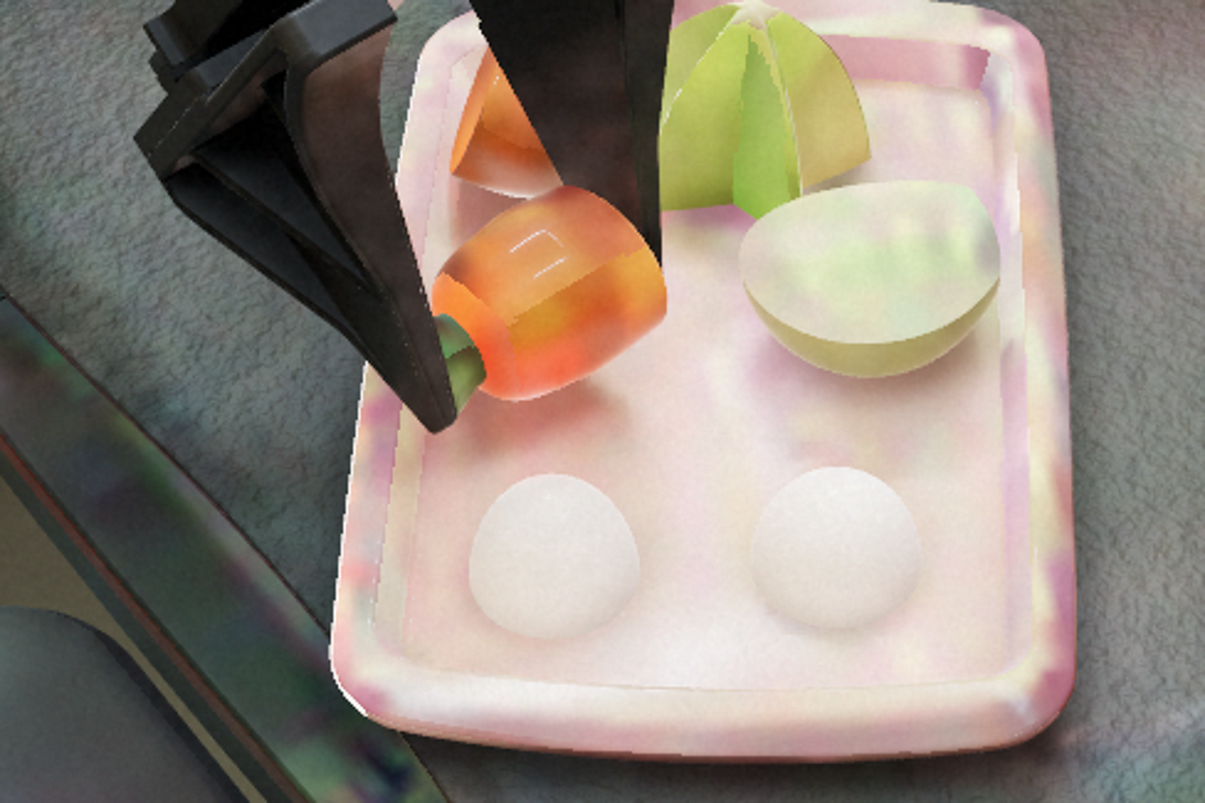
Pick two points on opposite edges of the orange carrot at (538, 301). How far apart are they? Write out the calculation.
Physical span ~ 3.8 cm
Endpoints: (496, 216), (578, 380)
Apparent span = sqrt((578 - 496)**2 + (380 - 216)**2) = 183 px
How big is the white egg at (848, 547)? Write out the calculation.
Physical span ~ 3.5 cm
Endpoints: (750, 547), (921, 547)
Apparent span = 921 - 750 = 171 px
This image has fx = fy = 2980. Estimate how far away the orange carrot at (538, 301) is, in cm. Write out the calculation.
Distance from the camera = focal length * physical span / apparent span = 2980 * 3.8 / 183 = 61.9 cm
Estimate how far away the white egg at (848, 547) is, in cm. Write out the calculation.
Distance from the camera = focal length * physical span / apparent span = 2980 * 3.5 / 171 = 61.0 cm
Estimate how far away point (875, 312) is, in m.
0.633
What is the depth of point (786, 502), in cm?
61.2
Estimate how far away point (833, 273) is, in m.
0.643
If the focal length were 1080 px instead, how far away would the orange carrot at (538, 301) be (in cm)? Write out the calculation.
Distance from the camera = focal length * physical span / apparent span = 1080 * 3.8 / 183 = 22.4 cm
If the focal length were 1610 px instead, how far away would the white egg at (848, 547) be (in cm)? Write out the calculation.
Distance from the camera = focal length * physical span / apparent span = 1610 * 3.5 / 171 = 33.0 cm
